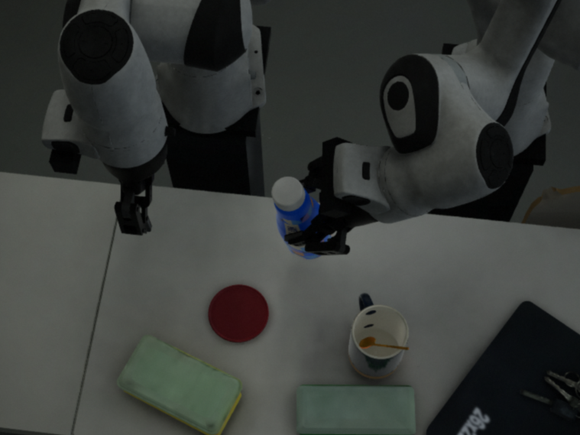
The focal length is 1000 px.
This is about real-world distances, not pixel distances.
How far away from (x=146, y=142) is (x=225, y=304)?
496 mm

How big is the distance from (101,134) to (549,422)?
0.772m

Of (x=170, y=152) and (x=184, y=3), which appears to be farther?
(x=170, y=152)

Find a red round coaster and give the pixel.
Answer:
[231, 306]

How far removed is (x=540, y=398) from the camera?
1.408 metres

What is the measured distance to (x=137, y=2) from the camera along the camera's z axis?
3.206 ft

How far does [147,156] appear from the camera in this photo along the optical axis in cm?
105.5

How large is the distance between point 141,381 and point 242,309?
0.613 feet

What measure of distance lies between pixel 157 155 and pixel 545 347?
0.680 meters

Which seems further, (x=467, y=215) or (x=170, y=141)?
(x=467, y=215)

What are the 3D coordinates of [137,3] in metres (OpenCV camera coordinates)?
(-0.150, -0.210, 0.977)

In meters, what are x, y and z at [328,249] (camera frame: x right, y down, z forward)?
(0.049, 0.040, 1.246)

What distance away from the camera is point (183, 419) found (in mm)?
1372

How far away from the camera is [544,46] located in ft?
4.161

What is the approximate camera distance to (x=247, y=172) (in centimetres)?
170.0

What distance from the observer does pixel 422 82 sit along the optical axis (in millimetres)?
1096

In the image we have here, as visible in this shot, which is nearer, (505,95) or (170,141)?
(505,95)

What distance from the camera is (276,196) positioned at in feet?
4.069
